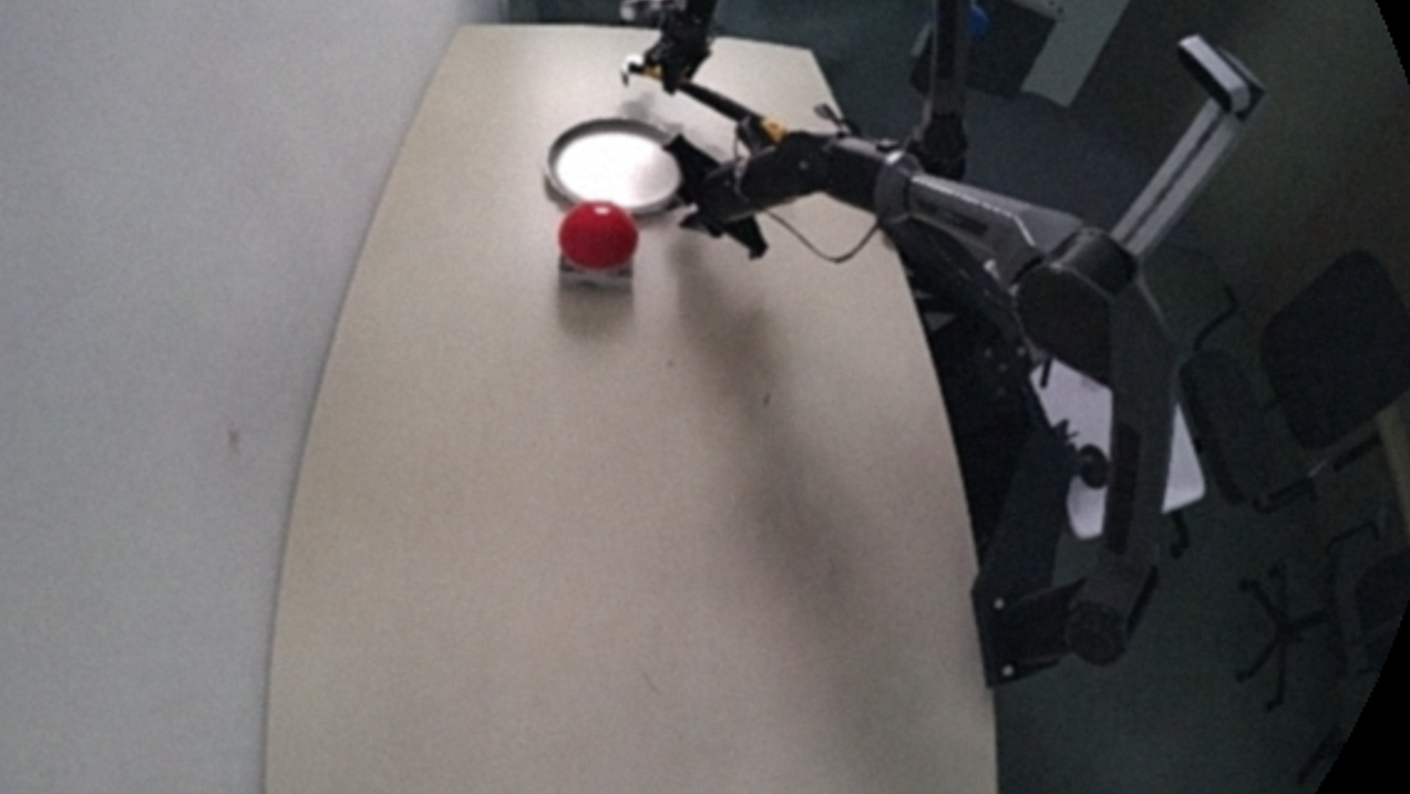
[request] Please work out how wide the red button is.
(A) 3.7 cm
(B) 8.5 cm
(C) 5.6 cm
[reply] B
